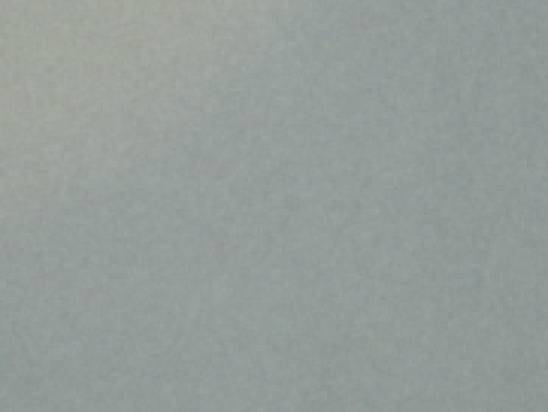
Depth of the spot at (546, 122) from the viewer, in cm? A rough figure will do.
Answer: 18
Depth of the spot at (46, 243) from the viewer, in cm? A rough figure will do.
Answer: 17
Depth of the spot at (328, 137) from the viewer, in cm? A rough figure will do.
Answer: 18
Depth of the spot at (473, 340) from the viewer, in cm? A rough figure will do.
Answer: 19
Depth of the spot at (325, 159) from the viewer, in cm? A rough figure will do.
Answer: 18
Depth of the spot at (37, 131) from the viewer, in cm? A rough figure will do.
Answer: 17
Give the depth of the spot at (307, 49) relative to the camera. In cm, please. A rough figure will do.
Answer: 18
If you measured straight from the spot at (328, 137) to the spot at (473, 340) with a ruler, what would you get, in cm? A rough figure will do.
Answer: 2
